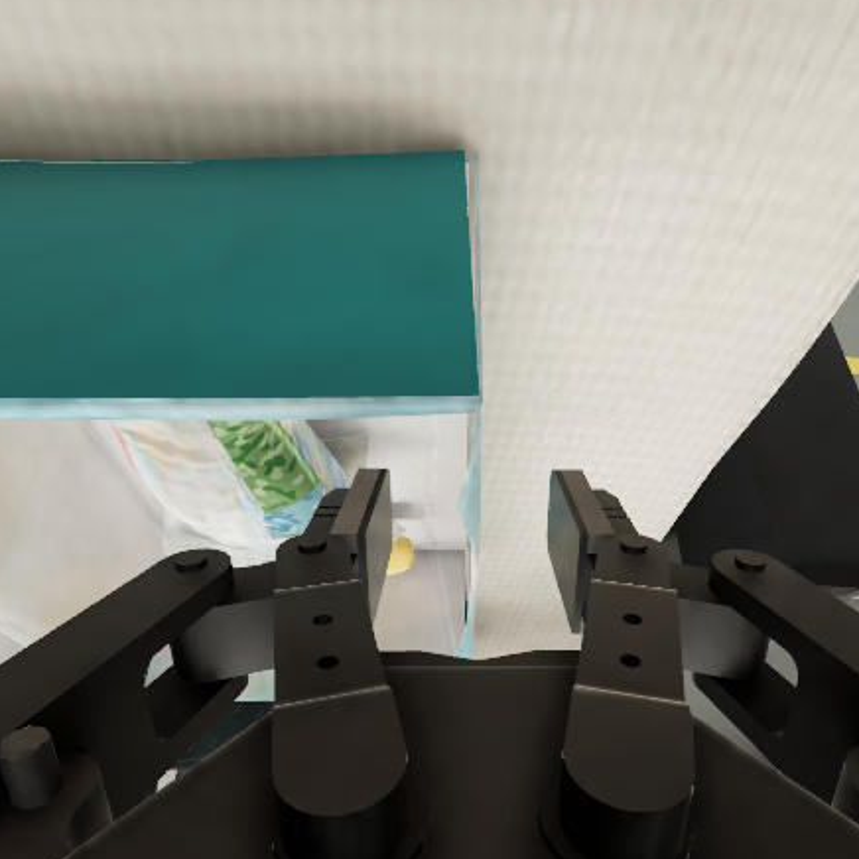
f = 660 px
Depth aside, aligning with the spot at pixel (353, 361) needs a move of 3 centimetres to the left and 3 centimetres up.
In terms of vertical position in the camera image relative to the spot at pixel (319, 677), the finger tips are further up.
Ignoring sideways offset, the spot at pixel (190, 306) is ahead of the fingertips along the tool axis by 4 centimetres.
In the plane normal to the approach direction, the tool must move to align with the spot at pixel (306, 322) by 4 centimetres to the left and 4 centimetres up.
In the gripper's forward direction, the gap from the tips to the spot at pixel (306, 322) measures 4 centimetres.
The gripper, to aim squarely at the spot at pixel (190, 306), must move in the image up.
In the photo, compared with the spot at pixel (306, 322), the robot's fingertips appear lower.
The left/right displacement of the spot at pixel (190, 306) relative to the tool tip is 7 centimetres to the left.
